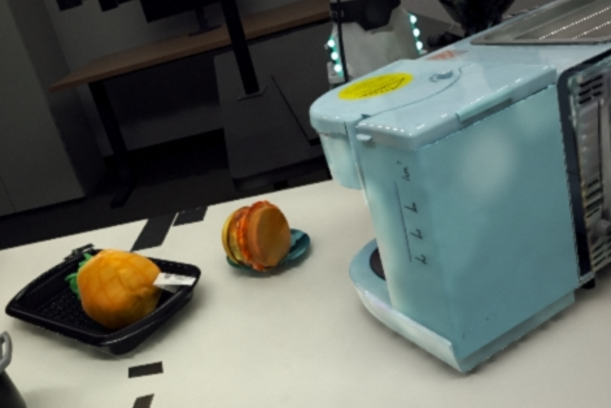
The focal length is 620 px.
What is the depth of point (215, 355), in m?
0.597
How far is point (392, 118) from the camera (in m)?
0.442
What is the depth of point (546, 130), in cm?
44.9
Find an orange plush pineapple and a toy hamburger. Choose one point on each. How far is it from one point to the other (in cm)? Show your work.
Orange plush pineapple: at (108, 293), depth ≈ 64.9 cm
Toy hamburger: at (243, 241), depth ≈ 68.0 cm
Offset in the image plane ≈ 15.1 cm
Depth offset = 68.0 − 64.9 = 3.1 cm
Distance = √(offset in the image plane² + depth offset²) = √(15.1² + 3.1²) = 15.4 cm
